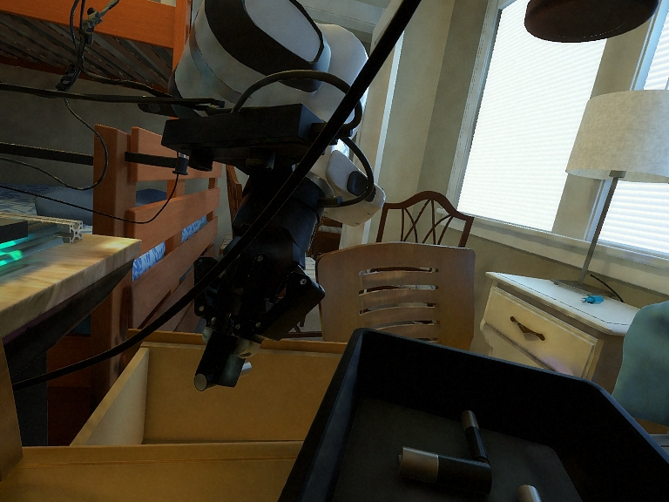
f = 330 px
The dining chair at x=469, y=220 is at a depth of 62.4 in.
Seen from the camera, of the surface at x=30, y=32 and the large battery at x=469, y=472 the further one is the surface at x=30, y=32.
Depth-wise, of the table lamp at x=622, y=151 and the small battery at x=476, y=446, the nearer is the small battery.
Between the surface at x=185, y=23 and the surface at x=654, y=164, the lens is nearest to the surface at x=654, y=164.
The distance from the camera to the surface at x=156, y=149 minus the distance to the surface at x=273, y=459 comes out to 29.6 in.
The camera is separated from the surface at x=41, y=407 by 17.1 in.
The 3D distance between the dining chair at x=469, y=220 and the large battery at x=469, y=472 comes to 60.7 in.
